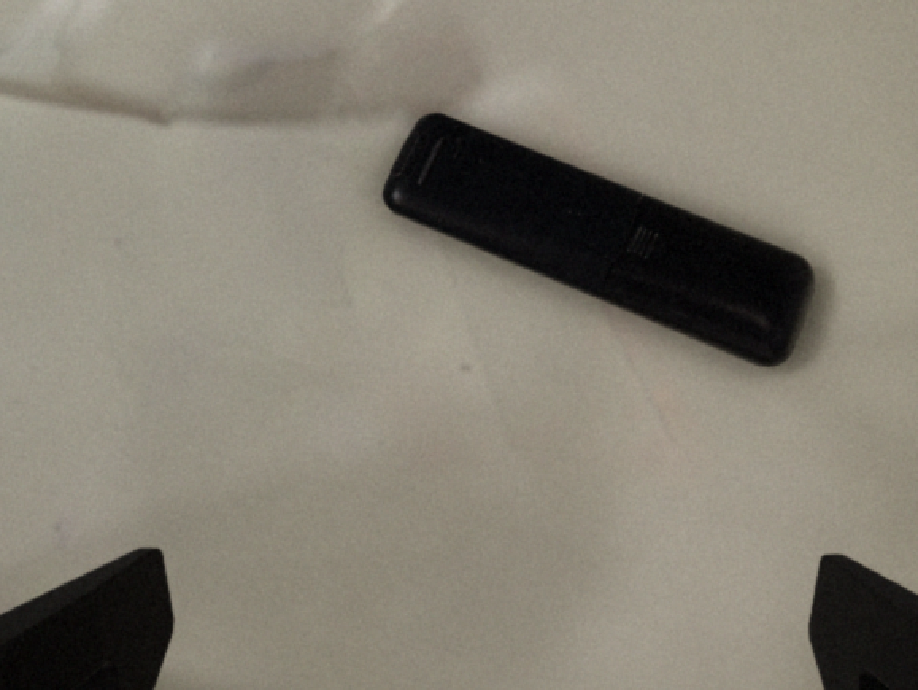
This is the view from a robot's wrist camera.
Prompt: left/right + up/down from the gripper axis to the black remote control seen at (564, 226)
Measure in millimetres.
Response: Move the gripper 20 mm to the right and 12 mm up.

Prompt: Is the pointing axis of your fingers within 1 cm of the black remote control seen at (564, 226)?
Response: nope

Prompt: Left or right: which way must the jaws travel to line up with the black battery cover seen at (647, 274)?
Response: Right, as far as I can tell.

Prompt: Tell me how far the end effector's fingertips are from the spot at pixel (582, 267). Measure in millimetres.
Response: About 144 mm.

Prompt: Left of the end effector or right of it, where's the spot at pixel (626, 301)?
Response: That's right.

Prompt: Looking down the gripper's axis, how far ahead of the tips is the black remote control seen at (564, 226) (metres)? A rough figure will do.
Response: About 0.15 m.

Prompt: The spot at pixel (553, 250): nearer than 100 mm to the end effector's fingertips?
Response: nope

